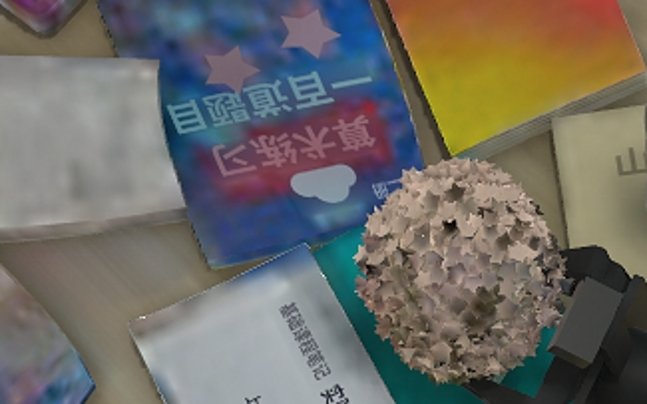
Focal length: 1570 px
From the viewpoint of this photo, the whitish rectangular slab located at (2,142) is 113.9 centimeters away.
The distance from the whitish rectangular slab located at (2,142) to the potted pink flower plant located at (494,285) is 42.8 centimeters.
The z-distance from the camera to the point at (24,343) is 110.7 centimeters.
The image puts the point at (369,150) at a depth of 108.7 centimeters.
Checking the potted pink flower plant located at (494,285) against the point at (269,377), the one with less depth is the potted pink flower plant located at (494,285).
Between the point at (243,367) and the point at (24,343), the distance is 16.6 centimeters.
